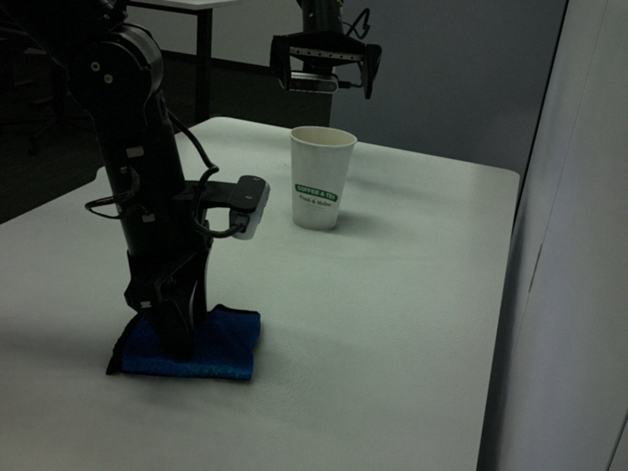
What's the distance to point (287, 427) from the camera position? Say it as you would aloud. Fifty centimetres.
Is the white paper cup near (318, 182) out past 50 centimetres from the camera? Yes.
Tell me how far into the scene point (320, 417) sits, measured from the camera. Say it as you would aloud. Fifty-one centimetres.
